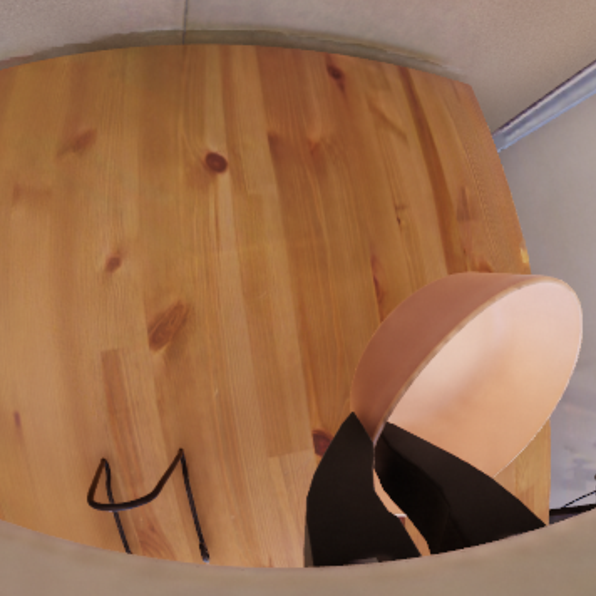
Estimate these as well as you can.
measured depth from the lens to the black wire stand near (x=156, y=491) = 193 mm
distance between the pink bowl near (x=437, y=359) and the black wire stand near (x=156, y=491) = 180 mm
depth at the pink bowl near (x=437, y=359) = 179 mm
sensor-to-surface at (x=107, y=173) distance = 328 mm
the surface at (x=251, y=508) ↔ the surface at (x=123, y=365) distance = 181 mm
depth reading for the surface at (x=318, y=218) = 384 mm
